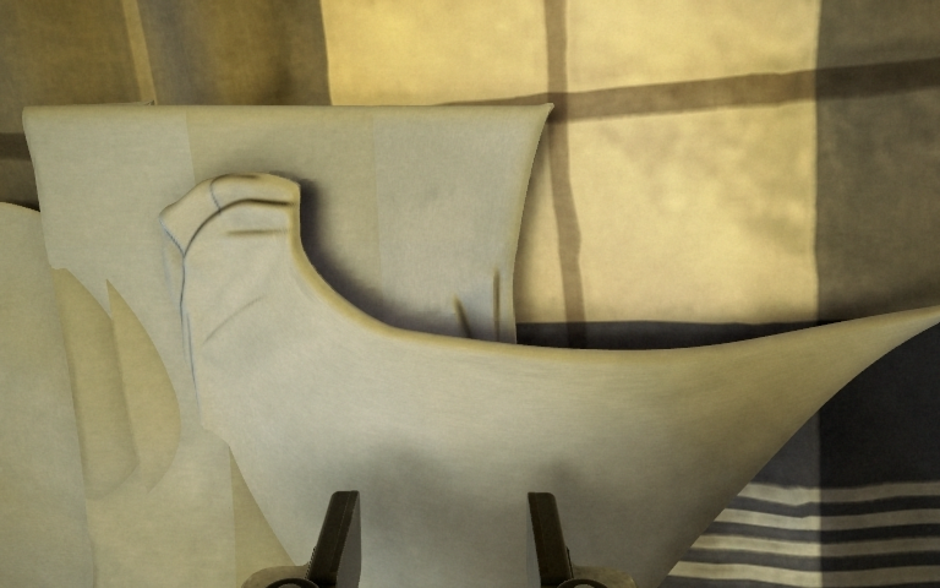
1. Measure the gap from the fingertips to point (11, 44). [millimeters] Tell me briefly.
Estimated at 216 millimeters.
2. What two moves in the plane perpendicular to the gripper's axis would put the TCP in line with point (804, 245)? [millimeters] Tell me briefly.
Move 111 millimeters right and 50 millimeters up.
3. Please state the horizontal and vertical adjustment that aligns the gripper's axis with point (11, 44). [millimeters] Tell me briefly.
Go 146 millimeters left and 111 millimeters up.
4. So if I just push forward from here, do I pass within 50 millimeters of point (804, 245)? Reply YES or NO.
NO.
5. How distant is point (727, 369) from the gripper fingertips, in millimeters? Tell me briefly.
Something like 82 millimeters.
